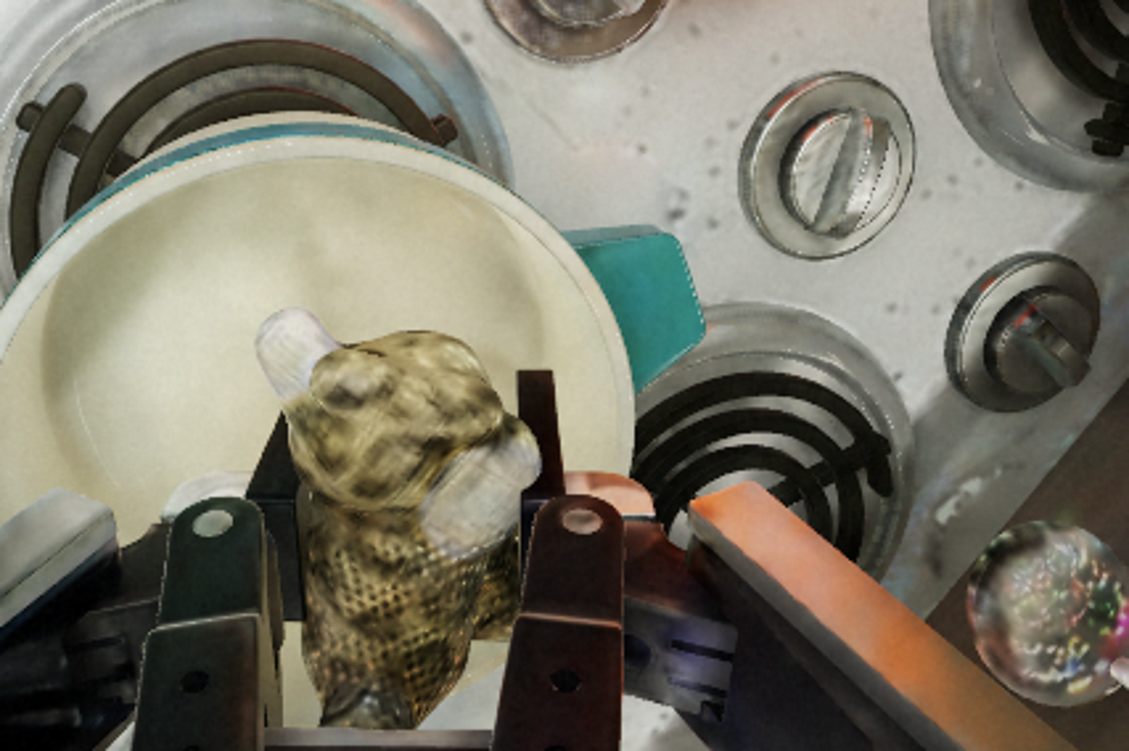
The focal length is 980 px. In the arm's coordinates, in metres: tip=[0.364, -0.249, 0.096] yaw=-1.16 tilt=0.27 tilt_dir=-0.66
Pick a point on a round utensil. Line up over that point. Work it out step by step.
Round utensil: pixel (1058, 628)
Spot straight below the gripper: (375, 281)
Error right in the picture ≈ 0.172 m
Error up in the picture ≈ -0.094 m
Picture right, in the arm's axes = (cos(yaw), sin(yaw)) = (cos(-1.16), sin(-1.16)) = (0.399, -0.917)
Picture up, in the arm's axes = (-sin(yaw), cos(yaw)) = (0.917, 0.399)
Move = error right × picture right + error up × picture up = 0.172 × (0.399, -0.917) + (-0.094) × (0.917, 0.399) = (-0.018, -0.195) m
Target = tip + move = (0.364, -0.249) + (-0.018, -0.195) = (0.346, -0.444) m
Length of the move = √((-0.018)² + (-0.195)²) = 0.196 m
Lined up before moving (within 0.02 m)? 0.196 ≥ 0.02, so no
